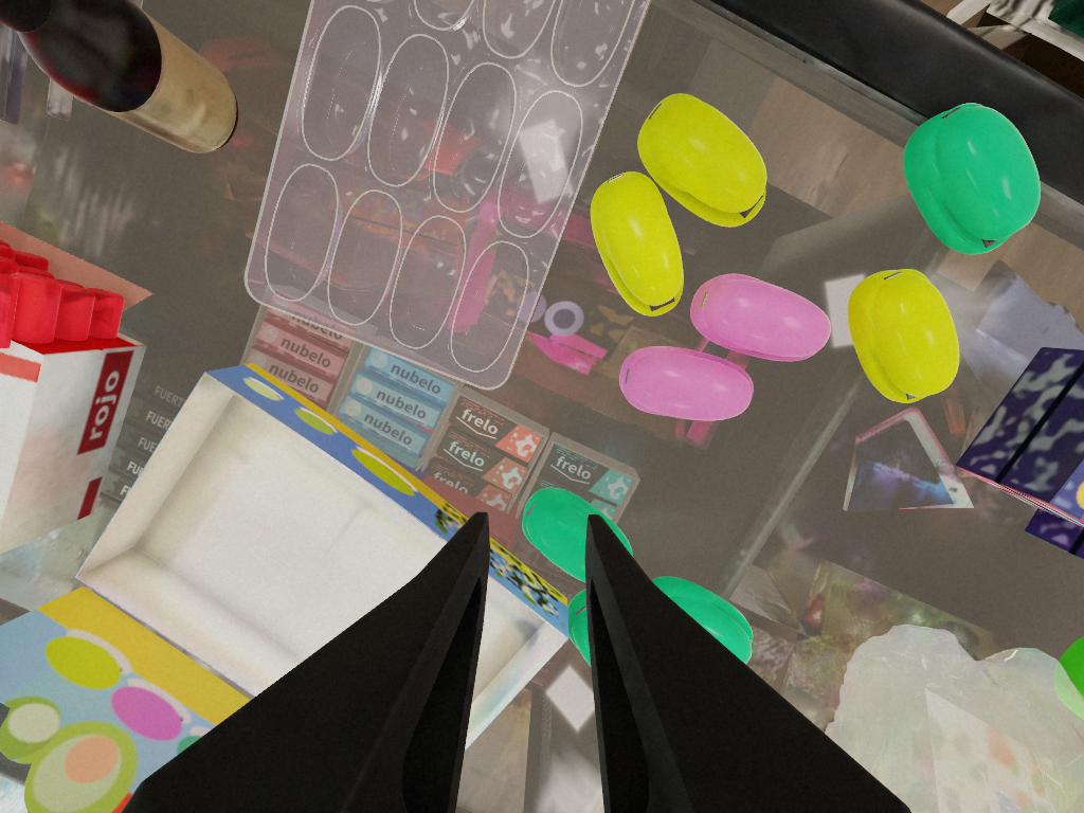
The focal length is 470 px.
Looking at the yellow oval block at x=649, y=240, how wide is it? No need to be exact.
3 centimeters

In this picture, how far from the camera is the green oval case at x=996, y=191? No need to be exact.
17 centimeters

how long is the thing, the pink oval block at x=694, y=389
No need to be exact.
6 centimeters

How far does the green oval case at x=996, y=191 extend at its longest? No need to be exact.
6 centimeters

